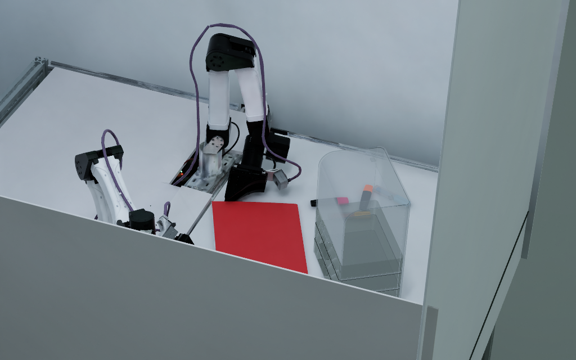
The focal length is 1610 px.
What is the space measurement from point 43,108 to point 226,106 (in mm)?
667

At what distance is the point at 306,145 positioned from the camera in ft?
15.174

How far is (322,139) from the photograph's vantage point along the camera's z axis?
4685 mm

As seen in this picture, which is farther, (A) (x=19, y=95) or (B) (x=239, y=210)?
(A) (x=19, y=95)

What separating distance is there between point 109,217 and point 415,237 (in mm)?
872

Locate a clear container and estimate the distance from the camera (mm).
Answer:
[367, 253], 3953 mm

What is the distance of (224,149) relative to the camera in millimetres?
4528

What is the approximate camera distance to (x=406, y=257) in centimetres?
423.8

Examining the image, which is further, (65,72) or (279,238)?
(65,72)

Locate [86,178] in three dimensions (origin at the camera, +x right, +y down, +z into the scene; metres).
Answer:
(-0.488, -0.005, 3.907)

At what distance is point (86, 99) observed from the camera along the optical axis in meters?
4.767

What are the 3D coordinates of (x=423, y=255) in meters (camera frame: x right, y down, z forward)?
(0.357, 0.198, 4.250)

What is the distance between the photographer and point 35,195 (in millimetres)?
4387

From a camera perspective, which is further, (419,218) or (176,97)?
(176,97)

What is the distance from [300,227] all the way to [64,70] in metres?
1.021

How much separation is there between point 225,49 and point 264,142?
0.918 feet

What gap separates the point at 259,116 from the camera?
434.6 cm

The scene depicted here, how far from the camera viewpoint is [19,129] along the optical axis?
15.199 feet
